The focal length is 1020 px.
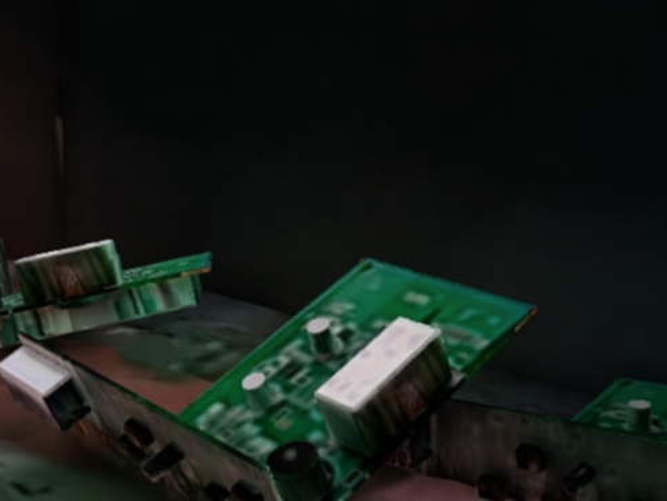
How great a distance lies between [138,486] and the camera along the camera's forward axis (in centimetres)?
25.1

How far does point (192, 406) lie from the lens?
0.829ft

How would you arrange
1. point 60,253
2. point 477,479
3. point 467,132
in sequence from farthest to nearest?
point 467,132 → point 60,253 → point 477,479

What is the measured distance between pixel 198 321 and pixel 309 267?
0.048 metres

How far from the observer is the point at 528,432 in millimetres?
238

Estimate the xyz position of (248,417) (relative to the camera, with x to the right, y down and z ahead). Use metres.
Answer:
(-0.020, 0.040, 0.243)

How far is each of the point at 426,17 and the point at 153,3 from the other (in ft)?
0.405

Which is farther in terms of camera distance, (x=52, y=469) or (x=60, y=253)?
(x=60, y=253)

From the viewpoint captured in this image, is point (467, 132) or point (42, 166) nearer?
point (467, 132)

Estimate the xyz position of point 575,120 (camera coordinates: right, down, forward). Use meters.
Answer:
(0.079, -0.043, 0.341)

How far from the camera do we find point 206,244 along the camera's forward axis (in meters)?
0.415

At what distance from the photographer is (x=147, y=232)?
43.0cm

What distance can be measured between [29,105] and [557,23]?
0.746 ft

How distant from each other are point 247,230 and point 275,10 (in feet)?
0.282

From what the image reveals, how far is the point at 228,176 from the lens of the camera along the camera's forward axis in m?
0.408

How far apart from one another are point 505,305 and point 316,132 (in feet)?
0.510

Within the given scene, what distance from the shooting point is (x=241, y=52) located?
1.318ft

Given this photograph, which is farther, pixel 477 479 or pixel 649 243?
pixel 649 243

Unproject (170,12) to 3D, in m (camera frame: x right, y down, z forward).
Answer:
(-0.067, -0.097, 0.417)

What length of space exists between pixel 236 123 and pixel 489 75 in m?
0.105

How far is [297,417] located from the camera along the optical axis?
23.8cm

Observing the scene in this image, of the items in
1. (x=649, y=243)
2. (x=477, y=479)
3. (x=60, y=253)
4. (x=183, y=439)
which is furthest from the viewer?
(x=649, y=243)

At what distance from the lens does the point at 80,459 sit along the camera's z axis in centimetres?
26.7
